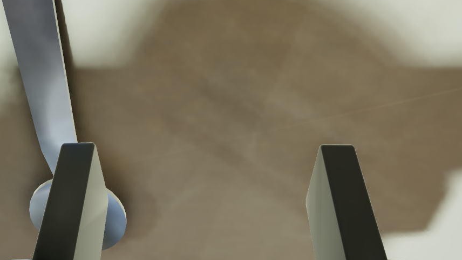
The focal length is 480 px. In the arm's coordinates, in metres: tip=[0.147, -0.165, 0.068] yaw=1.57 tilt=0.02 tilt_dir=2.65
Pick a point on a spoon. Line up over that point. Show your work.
Spoon: at (52, 88)
Where the gripper would land: (204, 70)
Offset right in the picture ≈ -0.042 m
Offset up in the picture ≈ 0.000 m
Picture right, in the arm's axes = (cos(yaw), sin(yaw)) = (cos(1.57), sin(1.57)) = (0.001, 1.000)
Picture up, in the arm's axes = (-sin(yaw), cos(yaw)) = (-1.000, 0.001)
Move = offset right * picture right + offset up * picture up = -0.042 * (0.001, 1.000) + 0.000 * (-1.000, 0.001) = (0.000, -0.042) m
New position = tip + move = (0.147, -0.165) + (0.000, -0.042) = (0.147, -0.207) m
Distance to move = sqrt(0.000^2 + (-0.042)^2) = 0.042 m
Already lined up (within 0.02 m)? 0.042 >= 0.02, so no
